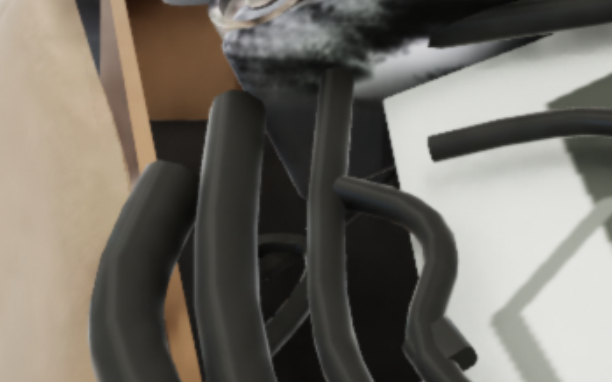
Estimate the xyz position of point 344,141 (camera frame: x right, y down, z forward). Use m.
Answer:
(0.006, -0.008, 0.255)

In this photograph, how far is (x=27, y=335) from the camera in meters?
0.310

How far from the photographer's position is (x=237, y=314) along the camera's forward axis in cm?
23.1

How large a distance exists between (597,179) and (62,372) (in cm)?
9.7

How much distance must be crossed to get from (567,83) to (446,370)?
0.222 feet

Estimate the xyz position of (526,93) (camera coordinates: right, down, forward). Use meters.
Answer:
(0.036, -0.016, 0.261)

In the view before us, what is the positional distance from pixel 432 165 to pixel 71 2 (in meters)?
0.170

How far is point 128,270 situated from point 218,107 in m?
0.037

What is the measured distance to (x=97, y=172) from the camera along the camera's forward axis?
32.2cm

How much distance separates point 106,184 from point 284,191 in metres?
0.136

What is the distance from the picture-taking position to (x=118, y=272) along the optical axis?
0.245 metres

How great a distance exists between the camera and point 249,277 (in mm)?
239

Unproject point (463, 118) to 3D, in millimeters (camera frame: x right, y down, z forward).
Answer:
(26, -12, 263)

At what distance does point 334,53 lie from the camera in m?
0.266

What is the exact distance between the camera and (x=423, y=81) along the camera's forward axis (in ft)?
0.895

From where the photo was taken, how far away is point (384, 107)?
0.895ft

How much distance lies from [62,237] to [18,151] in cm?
6.5

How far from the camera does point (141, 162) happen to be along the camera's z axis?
0.330 metres
